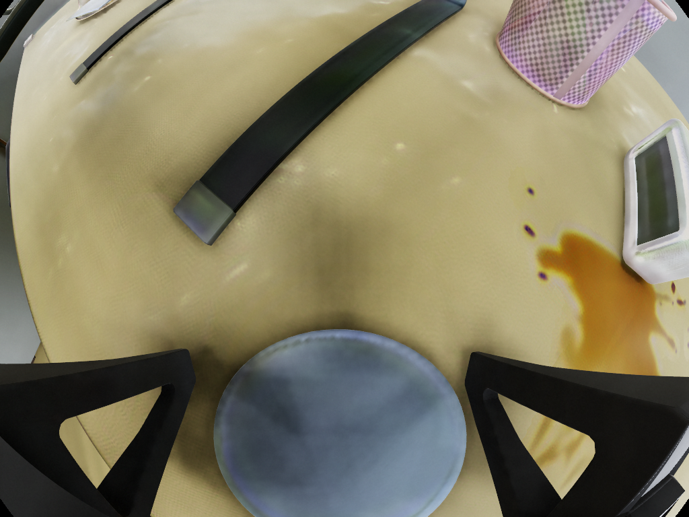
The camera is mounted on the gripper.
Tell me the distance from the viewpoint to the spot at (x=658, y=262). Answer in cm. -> 8.0 cm
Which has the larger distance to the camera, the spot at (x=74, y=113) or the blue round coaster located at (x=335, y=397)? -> The spot at (x=74, y=113)
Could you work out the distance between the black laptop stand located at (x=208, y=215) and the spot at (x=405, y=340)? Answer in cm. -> 9.2 cm
